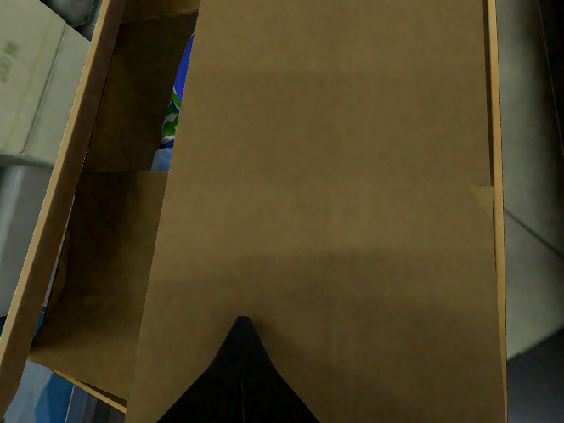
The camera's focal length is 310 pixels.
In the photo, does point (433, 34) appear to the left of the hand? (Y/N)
N
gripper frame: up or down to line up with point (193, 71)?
Up
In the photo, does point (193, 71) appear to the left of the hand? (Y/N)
Y
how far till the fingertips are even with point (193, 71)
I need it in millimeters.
About 46 millimeters
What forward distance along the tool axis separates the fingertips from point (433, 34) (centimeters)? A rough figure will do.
About 7 centimeters
